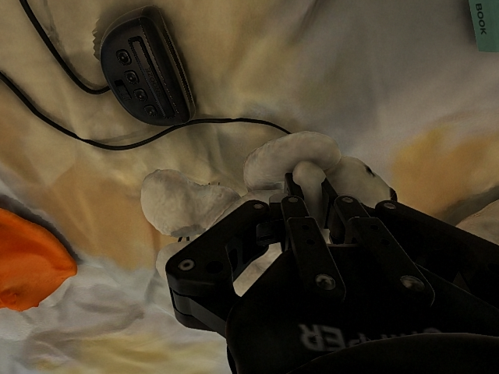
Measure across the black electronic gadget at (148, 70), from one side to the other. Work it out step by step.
Real size ~ 6.8 cm
Edges: (109, 87), (179, 58)
Size in the image = sqrt((179 - 109)**2 + (87 - 58)**2) = 76 px
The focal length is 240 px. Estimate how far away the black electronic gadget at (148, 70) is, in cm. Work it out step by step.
Depth = focal length * real size / size in the image = 240 * 6.8 / 76 = 21.5 cm
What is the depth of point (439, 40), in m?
0.23
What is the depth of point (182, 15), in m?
0.21
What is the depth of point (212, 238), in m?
0.10
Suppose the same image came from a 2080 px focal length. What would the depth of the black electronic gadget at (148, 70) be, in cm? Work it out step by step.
Depth = focal length * real size / size in the image = 2080 * 6.8 / 76 = 186.1 cm
